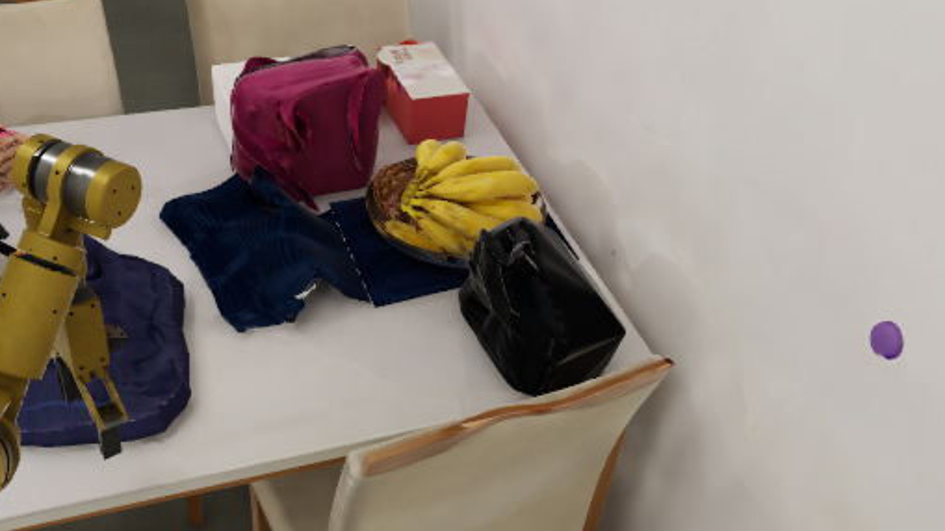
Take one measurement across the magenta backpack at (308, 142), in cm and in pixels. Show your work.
True span ≈ 25.1 cm
Opposite edges: (308, 54), (308, 206)
Span in pixels = 206 - 54 = 152 px
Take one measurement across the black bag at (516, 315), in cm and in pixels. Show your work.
True span ≈ 19.2 cm
Opposite edges: (478, 340), (588, 271)
Span in pixels = √((588 - 478)² + (340 - 271)²) = 130 px
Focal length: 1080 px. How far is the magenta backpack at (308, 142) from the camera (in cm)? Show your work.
Depth = focal length × true span / span in pixels = 1080 × 25.1 / 152 = 178.3 cm
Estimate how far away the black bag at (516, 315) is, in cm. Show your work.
Depth = focal length × true span / span in pixels = 1080 × 19.2 / 130 = 159.5 cm
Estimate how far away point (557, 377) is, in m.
1.530
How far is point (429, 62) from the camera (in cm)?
205.4
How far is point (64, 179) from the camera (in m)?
0.999
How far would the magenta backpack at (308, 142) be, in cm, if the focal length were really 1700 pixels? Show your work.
Depth = focal length × true span / span in pixels = 1700 × 25.1 / 152 = 280.7 cm
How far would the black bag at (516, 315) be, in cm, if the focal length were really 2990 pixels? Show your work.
Depth = focal length × true span / span in pixels = 2990 × 19.2 / 130 = 441.6 cm
